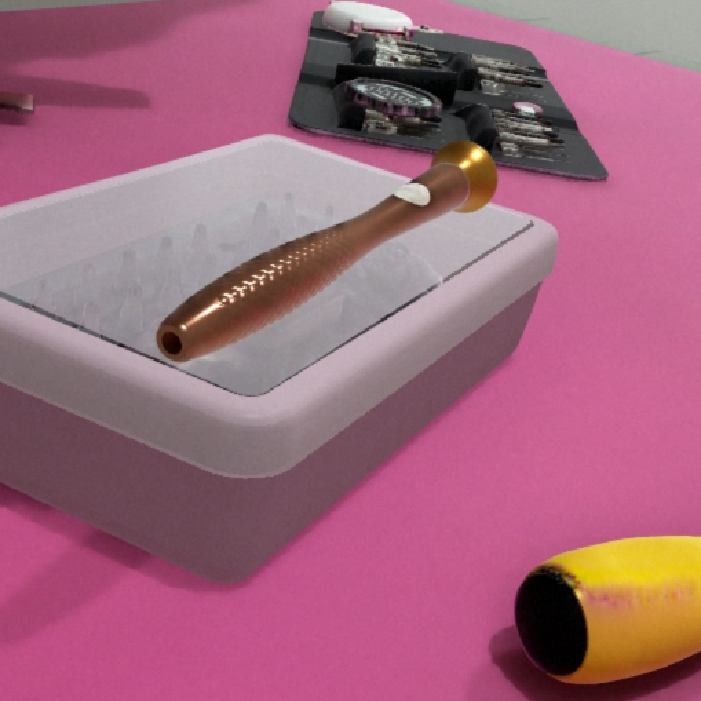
Is the round watch display disc at [402, 105] farther from the camera than the yellow screwdriver at [562, 620], or is it the other way around?
Answer:
round watch display disc
Estimate the camera's range to the point at [579, 524]. Answer in centimeters. Just the number.
Answer:
17.9
What is the depth value of the point at [165, 649] in centimeters? Just the number.
Answer:
13.8
